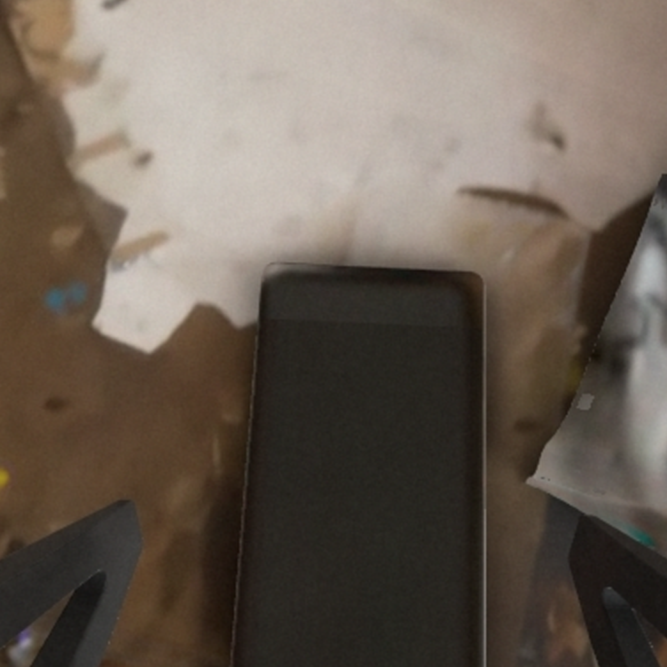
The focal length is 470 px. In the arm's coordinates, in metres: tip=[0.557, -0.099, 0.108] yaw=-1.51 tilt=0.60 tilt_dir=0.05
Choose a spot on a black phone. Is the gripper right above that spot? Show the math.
Black phone: pixel (330, 387)
Where the gripper would land: (356, 503)
Gap right in the picture ≈ -0.011 m
Gap up in the picture ≈ 0.037 m
Picture right, in the arm's axes = (cos(yaw), sin(yaw)) = (cos(-1.51), sin(-1.51)) = (0.061, -0.998)
Picture up, in the arm's axes = (-sin(yaw), cos(yaw)) = (0.998, 0.061)
Move = gap right × picture right + gap up × picture up = -0.011 × (0.061, -0.998) + 0.037 × (0.998, 0.061) = (0.036, 0.013) m
New position = tip + move = (0.557, -0.099) + (0.036, 0.013) = (0.593, -0.086) m
Length of the move = √(0.036² + 0.013²) = 0.038 m
Lined up (within 0.02 m)? 0.038 ≥ 0.02, so no
